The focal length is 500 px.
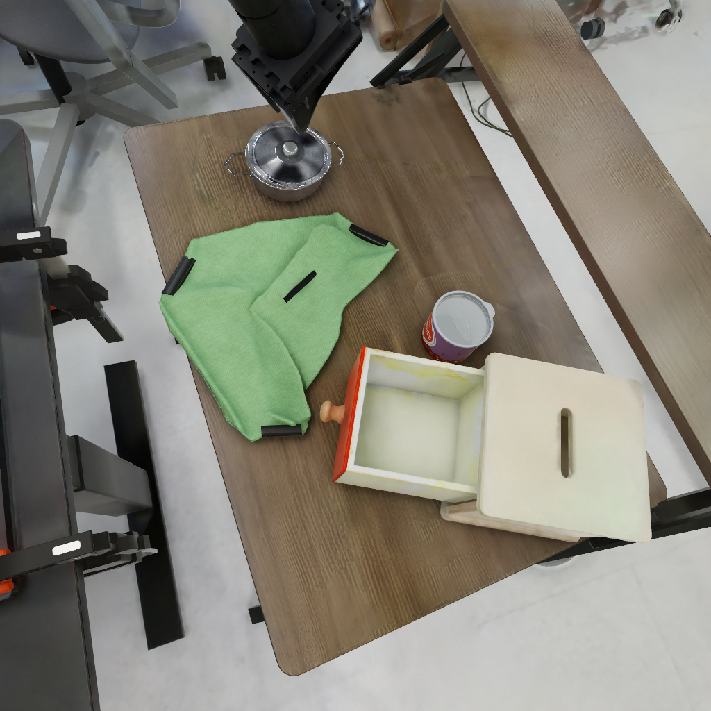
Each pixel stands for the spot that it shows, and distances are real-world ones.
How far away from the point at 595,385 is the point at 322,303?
0.952ft

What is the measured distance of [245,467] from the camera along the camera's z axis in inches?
19.42

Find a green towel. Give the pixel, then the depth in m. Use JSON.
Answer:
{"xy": [236, 307], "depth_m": 0.540}

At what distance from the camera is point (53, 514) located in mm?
396

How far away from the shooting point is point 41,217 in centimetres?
120.5

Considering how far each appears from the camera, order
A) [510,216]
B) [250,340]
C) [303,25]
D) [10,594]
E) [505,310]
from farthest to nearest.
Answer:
[510,216], [505,310], [250,340], [303,25], [10,594]

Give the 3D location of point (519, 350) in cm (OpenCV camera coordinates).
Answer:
(19.3, -0.6, 58.4)

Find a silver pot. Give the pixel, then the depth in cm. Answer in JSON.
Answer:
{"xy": [257, 180], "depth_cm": 58.8}

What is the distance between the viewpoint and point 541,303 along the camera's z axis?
2.006ft

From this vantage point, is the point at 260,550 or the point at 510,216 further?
the point at 510,216

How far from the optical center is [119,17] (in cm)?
89.0

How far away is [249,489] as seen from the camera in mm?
487

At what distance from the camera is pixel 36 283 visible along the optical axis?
45.8 cm

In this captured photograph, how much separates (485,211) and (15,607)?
2.067ft

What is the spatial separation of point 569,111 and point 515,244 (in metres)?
0.157

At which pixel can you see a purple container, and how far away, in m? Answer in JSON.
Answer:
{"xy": [441, 349], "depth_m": 0.537}

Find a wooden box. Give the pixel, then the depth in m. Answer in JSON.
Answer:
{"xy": [580, 475], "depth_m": 0.425}

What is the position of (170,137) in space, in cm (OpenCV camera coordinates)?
(-22.9, -26.9, 61.4)

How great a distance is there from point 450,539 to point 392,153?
48.1cm

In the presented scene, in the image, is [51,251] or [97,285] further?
[97,285]

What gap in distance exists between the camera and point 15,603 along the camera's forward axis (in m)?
0.373
